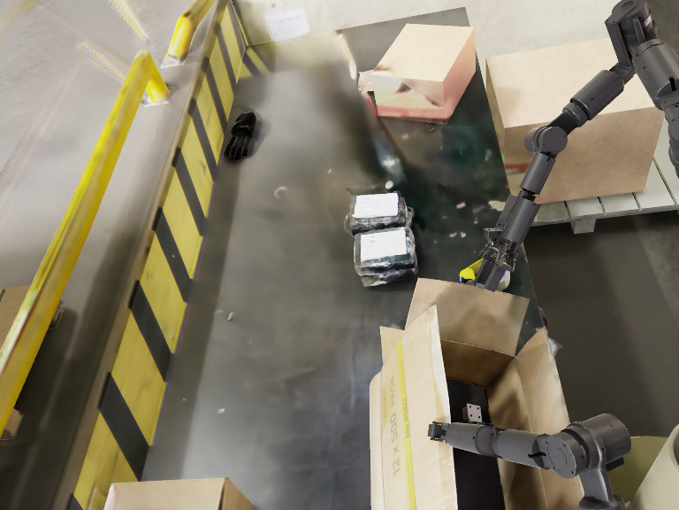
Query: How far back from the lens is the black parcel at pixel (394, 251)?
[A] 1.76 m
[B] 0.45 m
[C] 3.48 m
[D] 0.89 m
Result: A
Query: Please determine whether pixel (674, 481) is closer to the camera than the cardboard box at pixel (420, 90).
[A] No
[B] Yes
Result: B
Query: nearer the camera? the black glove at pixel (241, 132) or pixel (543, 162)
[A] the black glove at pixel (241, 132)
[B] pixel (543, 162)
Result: B
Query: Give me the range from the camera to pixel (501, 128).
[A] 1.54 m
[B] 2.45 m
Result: B
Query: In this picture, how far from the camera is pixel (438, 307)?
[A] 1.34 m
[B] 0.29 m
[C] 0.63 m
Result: A
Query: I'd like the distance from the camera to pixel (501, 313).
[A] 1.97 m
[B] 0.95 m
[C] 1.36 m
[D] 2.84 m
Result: C
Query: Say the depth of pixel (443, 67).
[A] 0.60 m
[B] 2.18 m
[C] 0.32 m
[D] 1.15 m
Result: B
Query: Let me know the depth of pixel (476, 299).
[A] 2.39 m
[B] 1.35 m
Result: B
